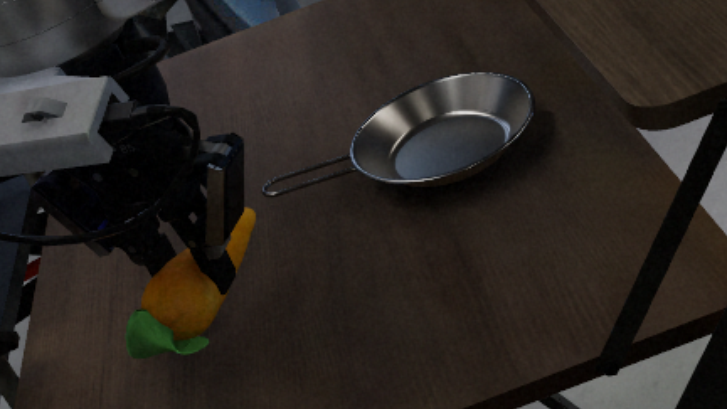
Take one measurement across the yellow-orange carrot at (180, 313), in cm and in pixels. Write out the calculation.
Physical size ≈ 4.3 cm
Endpoints: (143, 293), (208, 328)
Size in pixels = √((208 - 143)² + (328 - 293)²) = 74 px
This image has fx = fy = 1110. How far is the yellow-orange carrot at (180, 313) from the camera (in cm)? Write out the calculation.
Depth = focal length × physical size / size in pixels = 1110 × 4.3 / 74 = 64.5 cm
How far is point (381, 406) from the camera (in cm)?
60.6
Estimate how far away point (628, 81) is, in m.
0.552
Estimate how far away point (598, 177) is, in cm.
72.2
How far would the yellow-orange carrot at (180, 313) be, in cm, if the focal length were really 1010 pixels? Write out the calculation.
Depth = focal length × physical size / size in pixels = 1010 × 4.3 / 74 = 58.7 cm
